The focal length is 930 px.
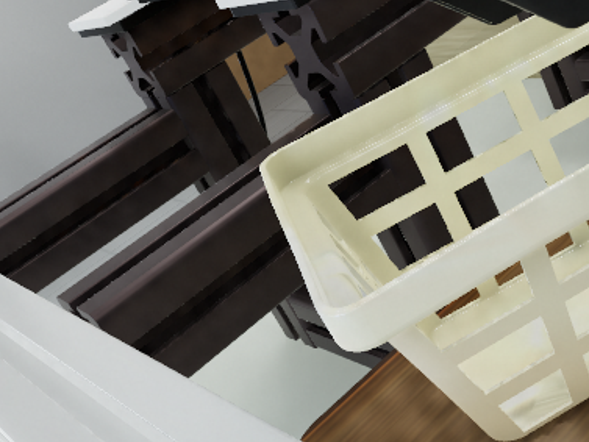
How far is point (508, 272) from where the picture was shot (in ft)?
0.91

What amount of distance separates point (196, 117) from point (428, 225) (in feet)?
0.59

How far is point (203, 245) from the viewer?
0.32 m

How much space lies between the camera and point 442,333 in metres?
0.27

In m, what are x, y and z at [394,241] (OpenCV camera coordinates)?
(0.043, 0.009, 0.393)

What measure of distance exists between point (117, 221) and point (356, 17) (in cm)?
20.0

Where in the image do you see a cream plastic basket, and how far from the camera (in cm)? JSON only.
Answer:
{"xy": [536, 339], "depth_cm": 24.1}

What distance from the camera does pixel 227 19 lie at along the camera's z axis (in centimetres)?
52.1

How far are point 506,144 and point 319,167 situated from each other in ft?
0.18

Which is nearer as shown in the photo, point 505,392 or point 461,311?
point 505,392

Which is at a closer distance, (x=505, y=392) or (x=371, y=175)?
(x=505, y=392)

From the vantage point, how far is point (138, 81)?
1.693ft

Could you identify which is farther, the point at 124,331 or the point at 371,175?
the point at 371,175

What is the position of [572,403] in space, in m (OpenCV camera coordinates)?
(0.065, 0.043, 0.213)

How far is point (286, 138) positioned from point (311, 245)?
5.93 inches

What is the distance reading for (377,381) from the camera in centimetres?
26.4

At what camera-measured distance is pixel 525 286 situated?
264 millimetres

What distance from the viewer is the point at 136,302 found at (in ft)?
1.02
